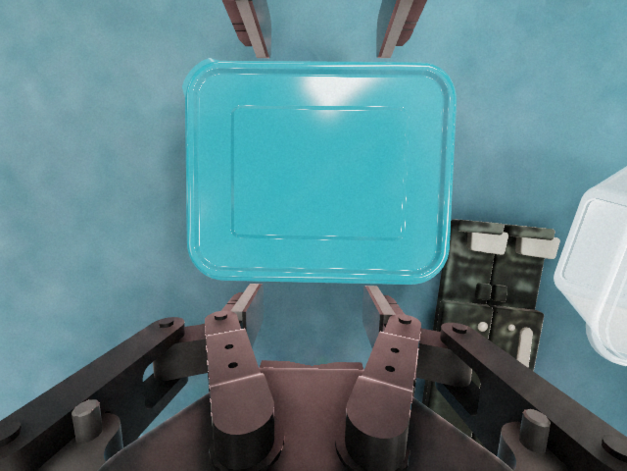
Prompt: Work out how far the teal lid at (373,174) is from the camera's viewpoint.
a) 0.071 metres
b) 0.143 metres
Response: b) 0.143 metres

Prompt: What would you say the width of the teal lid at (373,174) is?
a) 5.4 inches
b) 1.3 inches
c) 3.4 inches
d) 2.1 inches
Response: a) 5.4 inches

